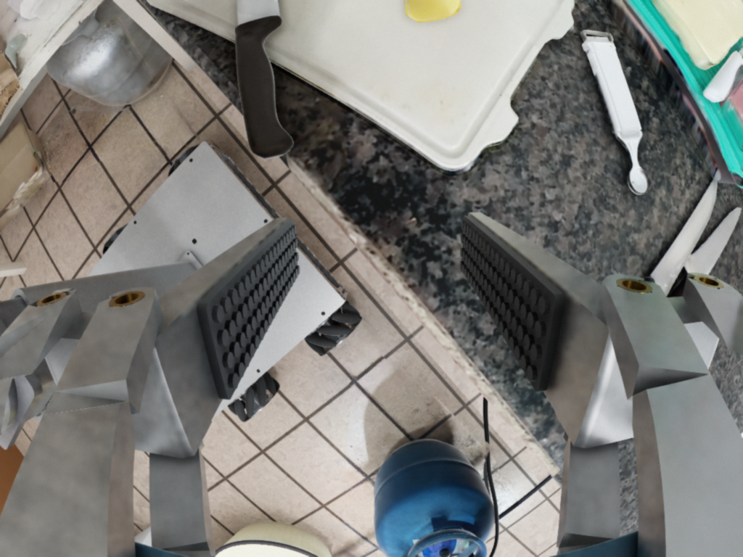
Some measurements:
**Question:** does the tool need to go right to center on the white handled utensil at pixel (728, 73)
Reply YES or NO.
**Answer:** YES.

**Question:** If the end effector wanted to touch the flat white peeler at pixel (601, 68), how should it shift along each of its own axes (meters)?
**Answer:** Right 0.213 metres, then up 0.128 metres, then forward 0.199 metres.

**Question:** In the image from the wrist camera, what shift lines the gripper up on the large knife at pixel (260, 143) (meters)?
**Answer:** Left 0.088 metres, then up 0.039 metres.

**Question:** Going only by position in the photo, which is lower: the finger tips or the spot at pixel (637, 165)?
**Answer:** The finger tips.

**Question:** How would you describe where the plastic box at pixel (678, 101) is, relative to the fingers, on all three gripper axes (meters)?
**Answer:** Right 0.326 metres, then up 0.117 metres, then forward 0.203 metres.

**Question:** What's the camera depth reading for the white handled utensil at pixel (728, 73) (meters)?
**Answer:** 0.220 metres.

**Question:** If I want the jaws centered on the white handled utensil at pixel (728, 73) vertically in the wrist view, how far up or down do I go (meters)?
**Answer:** Up 0.156 metres.

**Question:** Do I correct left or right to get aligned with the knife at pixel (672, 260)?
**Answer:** Right.

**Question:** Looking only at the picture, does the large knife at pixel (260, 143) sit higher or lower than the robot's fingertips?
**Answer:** Higher.

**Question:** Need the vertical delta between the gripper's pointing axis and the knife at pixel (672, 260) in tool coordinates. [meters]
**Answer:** Down 0.052 metres.

